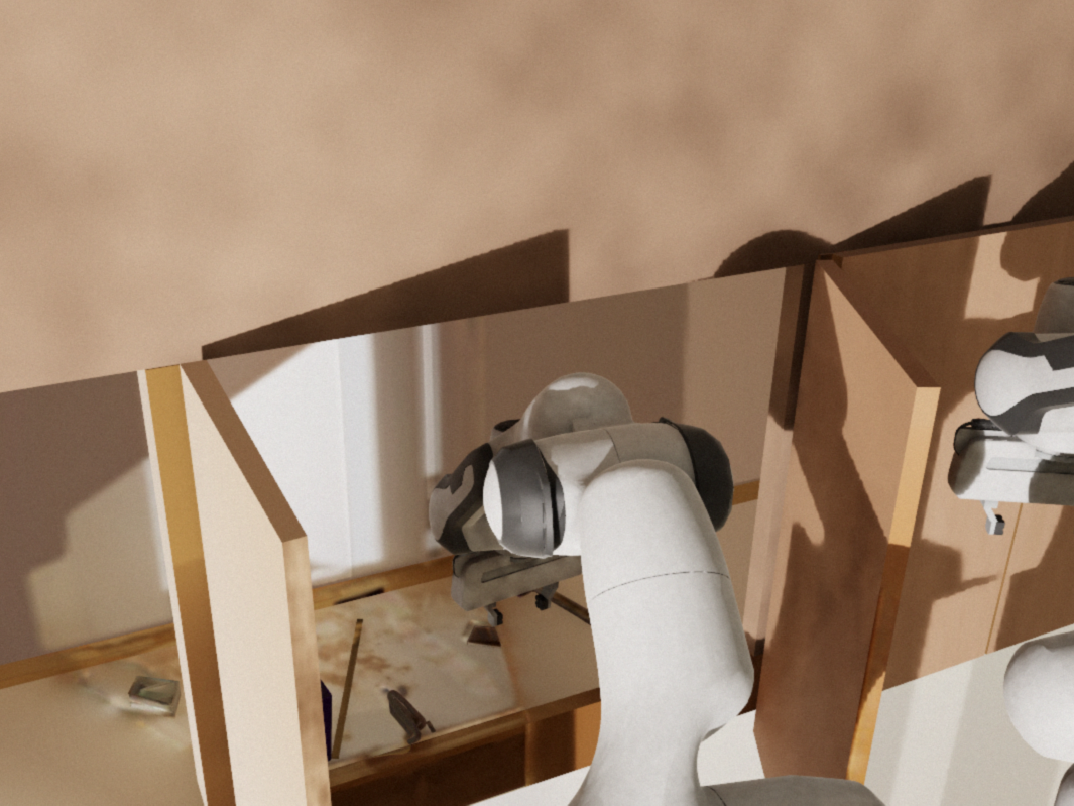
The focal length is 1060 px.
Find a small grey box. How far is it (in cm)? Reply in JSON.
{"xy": [139, 695], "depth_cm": 137.2}
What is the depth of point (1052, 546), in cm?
159.7
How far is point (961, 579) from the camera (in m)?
1.538
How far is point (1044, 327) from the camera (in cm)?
108.9
